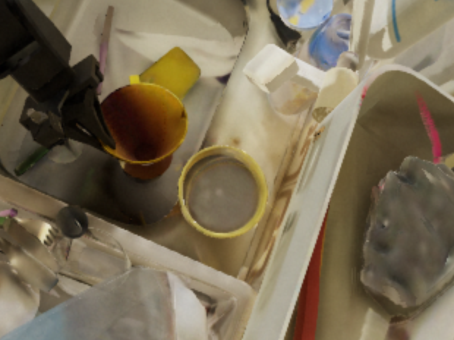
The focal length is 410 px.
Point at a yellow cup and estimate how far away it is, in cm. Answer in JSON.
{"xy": [220, 200], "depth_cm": 53.3}
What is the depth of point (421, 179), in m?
0.23
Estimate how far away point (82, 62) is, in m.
0.48
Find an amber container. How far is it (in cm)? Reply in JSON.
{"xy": [160, 123], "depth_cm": 59.3}
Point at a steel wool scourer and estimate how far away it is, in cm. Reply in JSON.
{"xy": [409, 245], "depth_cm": 24.6}
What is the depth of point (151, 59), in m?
0.72
